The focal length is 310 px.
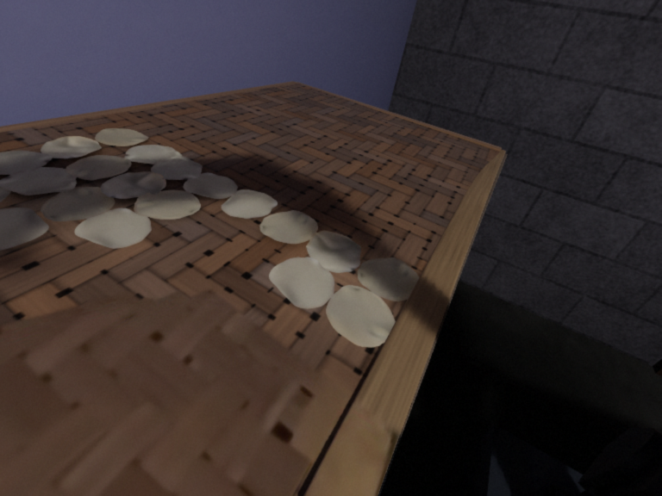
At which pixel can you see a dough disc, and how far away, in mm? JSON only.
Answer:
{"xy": [329, 254], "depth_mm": 305}

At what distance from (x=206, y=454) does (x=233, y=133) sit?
1.480ft

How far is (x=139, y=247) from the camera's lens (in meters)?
0.269

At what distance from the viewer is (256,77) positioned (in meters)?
0.754

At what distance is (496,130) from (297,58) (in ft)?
3.446

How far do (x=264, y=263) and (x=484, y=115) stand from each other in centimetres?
154.0

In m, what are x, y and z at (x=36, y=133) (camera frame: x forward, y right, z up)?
(0.387, -0.367, 0.142)

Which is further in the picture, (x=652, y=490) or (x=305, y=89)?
(x=305, y=89)

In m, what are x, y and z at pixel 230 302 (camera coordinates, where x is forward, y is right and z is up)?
(0.241, -0.078, -0.043)

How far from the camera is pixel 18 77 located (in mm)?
402

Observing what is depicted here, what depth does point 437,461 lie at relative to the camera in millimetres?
1011

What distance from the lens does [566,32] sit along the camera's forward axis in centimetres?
120.4

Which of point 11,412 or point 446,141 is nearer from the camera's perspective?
point 11,412

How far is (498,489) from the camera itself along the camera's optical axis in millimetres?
246

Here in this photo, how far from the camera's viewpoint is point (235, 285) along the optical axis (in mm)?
256

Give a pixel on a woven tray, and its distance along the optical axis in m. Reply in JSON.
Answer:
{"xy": [246, 386], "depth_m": 0.194}

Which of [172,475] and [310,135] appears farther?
[310,135]

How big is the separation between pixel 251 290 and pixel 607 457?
0.847 ft

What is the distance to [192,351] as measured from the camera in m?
0.205
